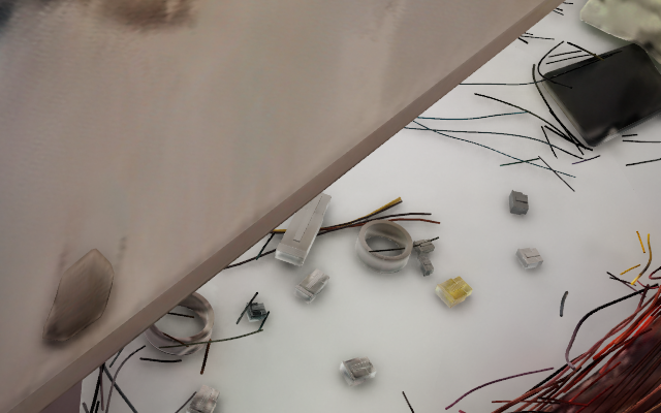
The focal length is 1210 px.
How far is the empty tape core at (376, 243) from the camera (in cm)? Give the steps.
Actual size ≈ 4.4 cm
Edge pixels: (357, 237), (409, 255)
Size in pixels = √((409 - 357)² + (255 - 237)²) = 55 px
Distance = focal length × actual size / size in pixels = 1210 × 4.4 / 55 = 96.8 cm
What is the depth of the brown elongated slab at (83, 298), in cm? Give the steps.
Actual size ≈ 1.9 cm
Edge pixels: (57, 289), (106, 306)
Size in pixels = √((106 - 57)² + (306 - 289)²) = 52 px
Distance = focal length × actual size / size in pixels = 1210 × 1.9 / 52 = 44.2 cm
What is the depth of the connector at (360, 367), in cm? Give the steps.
Actual size ≈ 2.3 cm
Edge pixels: (344, 377), (370, 361)
Size in pixels = √((370 - 344)² + (377 - 361)²) = 31 px
Distance = focal length × actual size / size in pixels = 1210 × 2.3 / 31 = 89.8 cm
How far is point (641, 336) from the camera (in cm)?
97.1
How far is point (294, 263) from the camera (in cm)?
95.5
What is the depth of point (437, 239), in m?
1.011
